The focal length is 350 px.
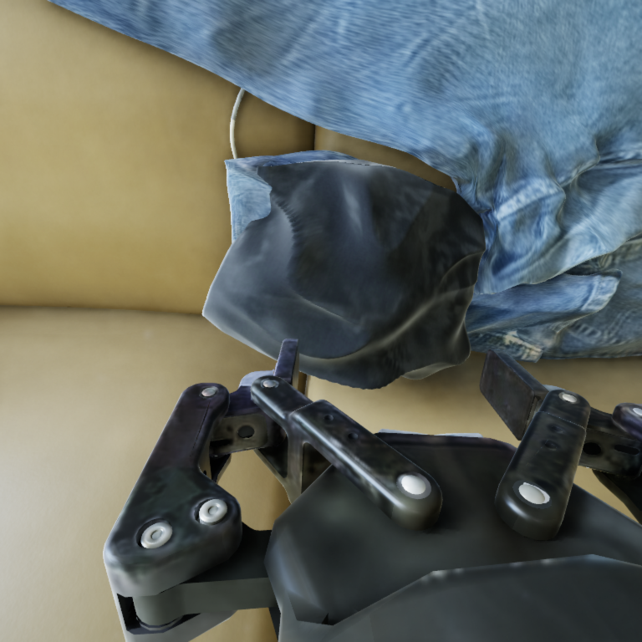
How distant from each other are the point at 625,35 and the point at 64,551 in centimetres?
47.9

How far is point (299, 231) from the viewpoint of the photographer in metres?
0.23

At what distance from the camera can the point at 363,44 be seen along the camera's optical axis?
0.761 feet

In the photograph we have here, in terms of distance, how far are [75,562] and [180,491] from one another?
22.1cm

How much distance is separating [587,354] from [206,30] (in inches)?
18.09

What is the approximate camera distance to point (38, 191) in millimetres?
310

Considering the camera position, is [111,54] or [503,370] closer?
[503,370]

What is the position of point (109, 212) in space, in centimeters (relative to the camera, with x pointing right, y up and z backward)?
(-19.8, 10.1, -32.3)

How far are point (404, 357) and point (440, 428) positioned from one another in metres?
0.08

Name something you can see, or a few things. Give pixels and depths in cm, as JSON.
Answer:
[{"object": "black cloth", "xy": [325, 255], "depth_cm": 23.5}]

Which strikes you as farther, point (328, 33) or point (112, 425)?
point (112, 425)

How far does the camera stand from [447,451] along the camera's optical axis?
0.09 meters

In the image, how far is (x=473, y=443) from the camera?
0.10 meters

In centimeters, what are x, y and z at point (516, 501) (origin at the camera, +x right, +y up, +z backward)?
(3.9, -3.6, -7.0)

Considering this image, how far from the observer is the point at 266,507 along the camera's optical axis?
10.42 inches

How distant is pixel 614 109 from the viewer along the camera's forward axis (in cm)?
23.7

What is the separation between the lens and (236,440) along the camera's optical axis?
11.1 cm

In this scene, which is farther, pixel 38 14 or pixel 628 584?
pixel 38 14
